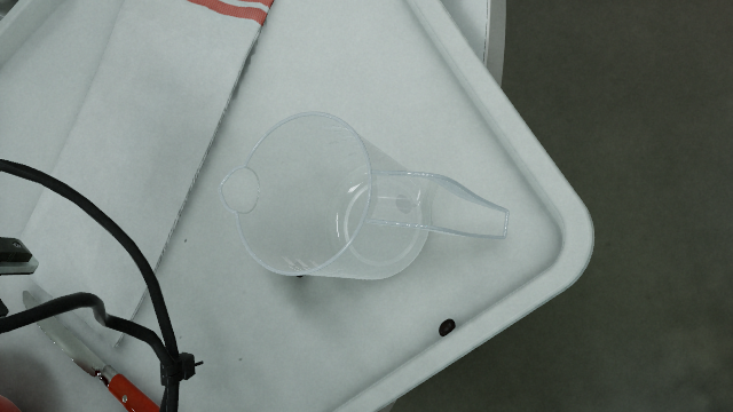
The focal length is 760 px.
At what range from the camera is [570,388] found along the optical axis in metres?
1.084

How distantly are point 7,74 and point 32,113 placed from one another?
59 millimetres

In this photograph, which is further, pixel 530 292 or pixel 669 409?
pixel 669 409

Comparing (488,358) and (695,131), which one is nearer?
(695,131)

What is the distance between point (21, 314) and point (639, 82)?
1.028m

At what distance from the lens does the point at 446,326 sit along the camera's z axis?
0.405 meters

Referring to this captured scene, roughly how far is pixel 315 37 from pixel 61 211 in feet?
0.802

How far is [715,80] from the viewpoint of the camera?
1.067 m

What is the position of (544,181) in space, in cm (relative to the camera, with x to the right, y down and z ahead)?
(8.7, -1.2, 37.2)

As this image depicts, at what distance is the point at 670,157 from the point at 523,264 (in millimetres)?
773

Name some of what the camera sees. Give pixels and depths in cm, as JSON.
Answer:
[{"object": "red handled utensil", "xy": [119, 381], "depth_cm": 51.1}, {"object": "clear plastic container", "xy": [290, 198], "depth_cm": 42.6}]

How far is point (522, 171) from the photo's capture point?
0.396 metres

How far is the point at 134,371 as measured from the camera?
0.518 meters

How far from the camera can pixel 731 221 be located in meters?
1.022

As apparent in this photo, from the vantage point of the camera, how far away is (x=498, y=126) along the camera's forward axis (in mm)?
391

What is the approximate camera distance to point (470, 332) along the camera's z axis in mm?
377

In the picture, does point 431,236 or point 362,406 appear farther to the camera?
point 431,236

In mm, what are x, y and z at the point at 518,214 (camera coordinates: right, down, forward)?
(80, 5, 402)
